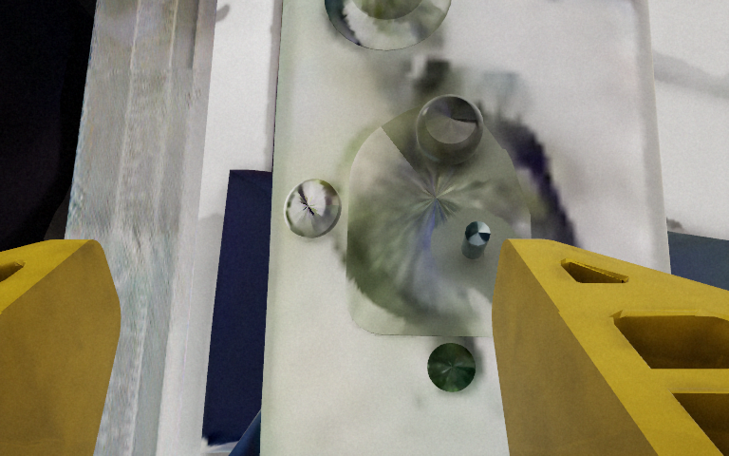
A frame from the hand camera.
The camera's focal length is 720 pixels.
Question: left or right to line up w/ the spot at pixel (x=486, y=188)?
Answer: right

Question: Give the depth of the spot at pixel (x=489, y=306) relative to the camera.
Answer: 169 millimeters

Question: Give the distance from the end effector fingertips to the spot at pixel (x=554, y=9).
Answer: 131 millimeters

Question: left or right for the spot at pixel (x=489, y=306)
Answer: right

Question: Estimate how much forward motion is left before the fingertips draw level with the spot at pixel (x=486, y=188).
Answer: 78 millimeters

